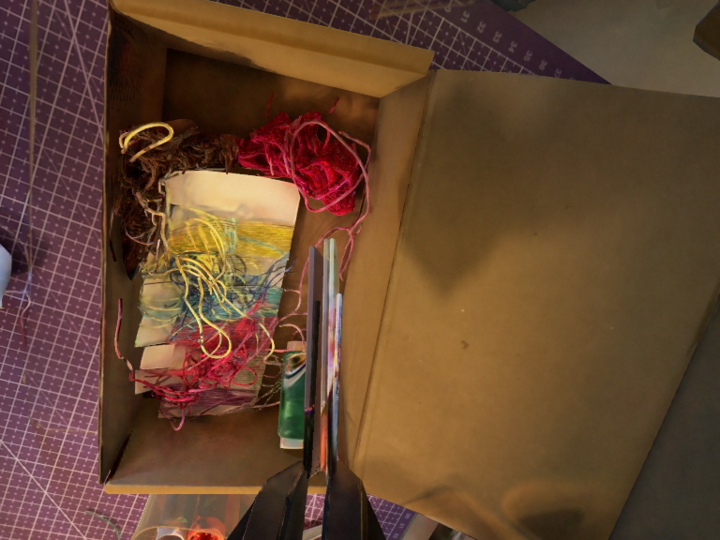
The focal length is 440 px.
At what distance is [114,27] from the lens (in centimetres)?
14.4

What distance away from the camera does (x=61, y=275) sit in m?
0.226

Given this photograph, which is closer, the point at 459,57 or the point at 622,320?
the point at 622,320

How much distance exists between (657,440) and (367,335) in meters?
0.122

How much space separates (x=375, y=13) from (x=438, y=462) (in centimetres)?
21.6

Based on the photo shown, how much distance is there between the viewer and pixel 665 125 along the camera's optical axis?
0.147m

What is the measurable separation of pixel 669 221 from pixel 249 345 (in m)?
0.199

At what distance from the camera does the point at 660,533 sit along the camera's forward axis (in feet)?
0.499

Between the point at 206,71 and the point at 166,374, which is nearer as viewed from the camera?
the point at 206,71

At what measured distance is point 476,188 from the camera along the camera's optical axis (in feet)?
0.559

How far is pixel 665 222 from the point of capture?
15.1cm

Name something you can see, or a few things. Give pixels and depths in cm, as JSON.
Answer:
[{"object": "thin flat strips", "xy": [324, 364], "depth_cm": 12.6}]

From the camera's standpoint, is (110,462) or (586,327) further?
(110,462)

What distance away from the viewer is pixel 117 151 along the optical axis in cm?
16.4

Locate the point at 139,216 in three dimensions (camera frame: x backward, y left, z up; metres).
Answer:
(-0.177, 0.089, 0.022)

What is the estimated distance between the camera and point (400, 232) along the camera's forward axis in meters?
0.186

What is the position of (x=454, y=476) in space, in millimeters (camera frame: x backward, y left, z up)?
(-204, -44, -96)

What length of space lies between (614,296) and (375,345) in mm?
99
